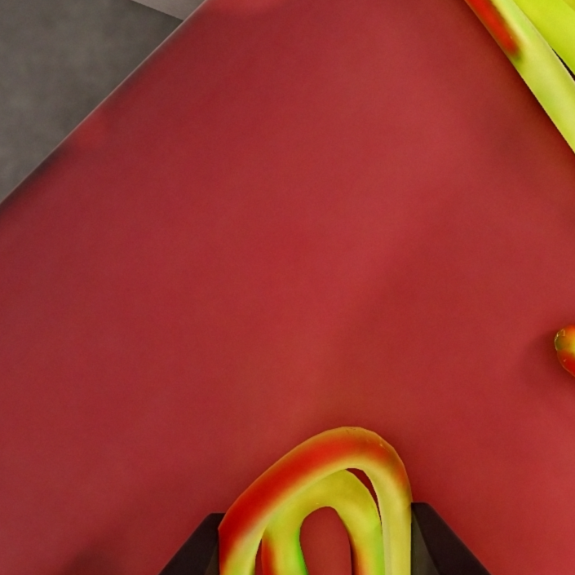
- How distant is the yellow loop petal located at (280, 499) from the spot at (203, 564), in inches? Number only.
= 0.5
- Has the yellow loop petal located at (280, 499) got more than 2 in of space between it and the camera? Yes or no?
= yes
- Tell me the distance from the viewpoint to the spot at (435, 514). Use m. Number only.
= 0.098
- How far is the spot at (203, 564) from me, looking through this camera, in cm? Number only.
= 8.9
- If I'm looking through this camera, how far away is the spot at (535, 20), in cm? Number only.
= 9.7
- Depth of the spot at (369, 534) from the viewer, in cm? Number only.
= 10.0
